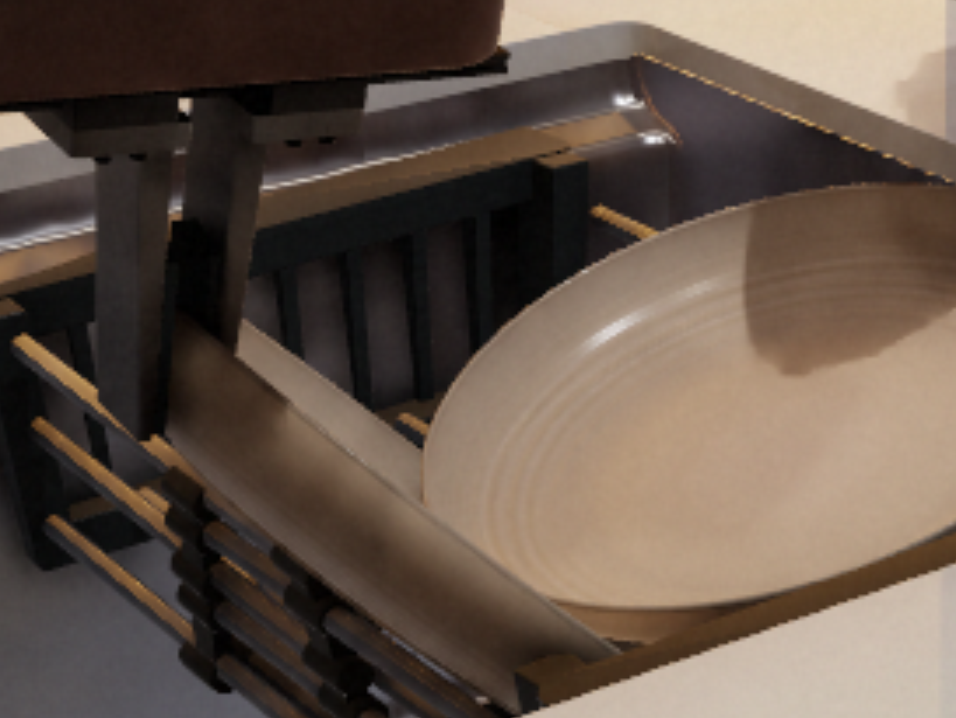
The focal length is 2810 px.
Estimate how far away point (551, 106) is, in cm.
97.8
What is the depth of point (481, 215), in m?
0.939
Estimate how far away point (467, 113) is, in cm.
96.1
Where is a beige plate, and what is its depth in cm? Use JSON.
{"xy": [358, 516], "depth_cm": 60.6}
